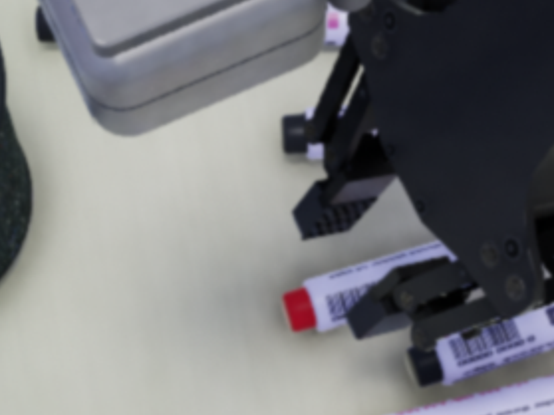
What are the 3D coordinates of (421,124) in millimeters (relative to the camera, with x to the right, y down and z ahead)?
(35, -20, 345)

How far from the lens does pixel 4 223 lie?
0.43 m

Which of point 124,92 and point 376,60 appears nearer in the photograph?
point 124,92

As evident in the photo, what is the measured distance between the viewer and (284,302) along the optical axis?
450 millimetres

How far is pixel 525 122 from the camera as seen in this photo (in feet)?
1.04

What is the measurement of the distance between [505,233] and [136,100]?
13.0cm

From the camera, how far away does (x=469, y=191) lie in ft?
1.10

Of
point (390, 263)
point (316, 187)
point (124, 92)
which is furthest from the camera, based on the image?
point (390, 263)

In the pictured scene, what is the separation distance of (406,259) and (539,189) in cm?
13.4

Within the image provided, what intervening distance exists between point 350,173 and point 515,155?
2.65 inches

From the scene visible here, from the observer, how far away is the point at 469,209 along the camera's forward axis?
0.34m

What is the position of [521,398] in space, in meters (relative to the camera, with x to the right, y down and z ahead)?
(0.074, 0.058, 0.440)

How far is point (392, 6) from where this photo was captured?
0.35 metres

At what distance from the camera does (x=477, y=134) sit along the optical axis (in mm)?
330

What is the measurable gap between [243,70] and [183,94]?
1.0cm

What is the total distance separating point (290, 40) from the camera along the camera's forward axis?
0.23 meters

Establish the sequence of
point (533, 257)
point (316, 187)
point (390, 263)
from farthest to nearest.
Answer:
point (390, 263)
point (316, 187)
point (533, 257)

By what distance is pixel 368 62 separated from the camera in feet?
1.18

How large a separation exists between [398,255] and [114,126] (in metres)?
0.24

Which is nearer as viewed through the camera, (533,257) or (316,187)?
(533,257)

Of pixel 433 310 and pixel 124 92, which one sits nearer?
pixel 124 92

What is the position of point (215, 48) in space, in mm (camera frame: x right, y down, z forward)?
(-9, -24, 220)

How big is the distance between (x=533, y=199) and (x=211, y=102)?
0.364ft
